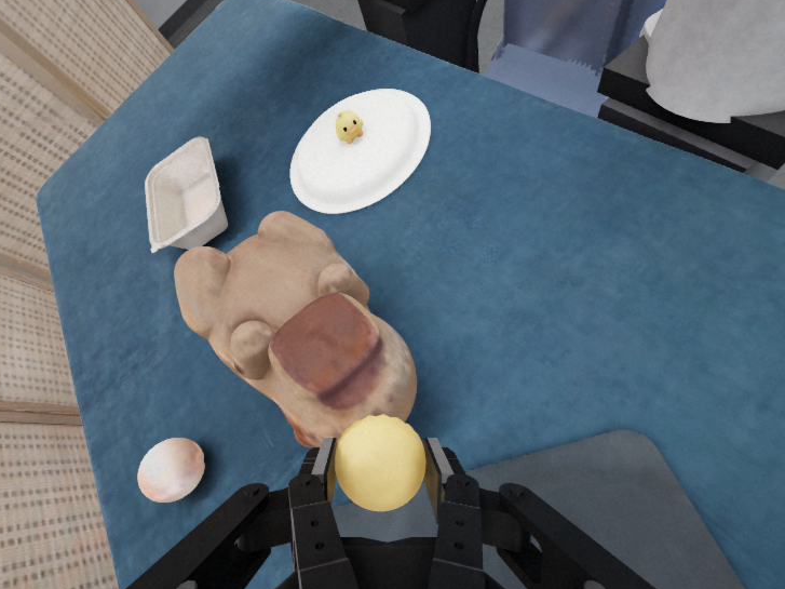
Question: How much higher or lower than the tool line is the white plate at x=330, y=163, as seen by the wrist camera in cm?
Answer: 25.0 cm up in the wrist view.

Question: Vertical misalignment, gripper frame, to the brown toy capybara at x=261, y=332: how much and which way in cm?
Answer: Estimate: 5.9 cm up.

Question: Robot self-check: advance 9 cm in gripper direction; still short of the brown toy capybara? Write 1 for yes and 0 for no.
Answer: 0

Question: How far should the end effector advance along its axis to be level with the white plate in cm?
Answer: 28.0 cm along the approach axis.

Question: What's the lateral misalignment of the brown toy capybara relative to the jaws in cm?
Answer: It comes to 7.8 cm to the left.

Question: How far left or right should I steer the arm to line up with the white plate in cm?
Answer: 5.6 cm to the left, approximately.

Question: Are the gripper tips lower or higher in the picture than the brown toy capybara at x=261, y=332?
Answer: The gripper tips are lower in the picture.

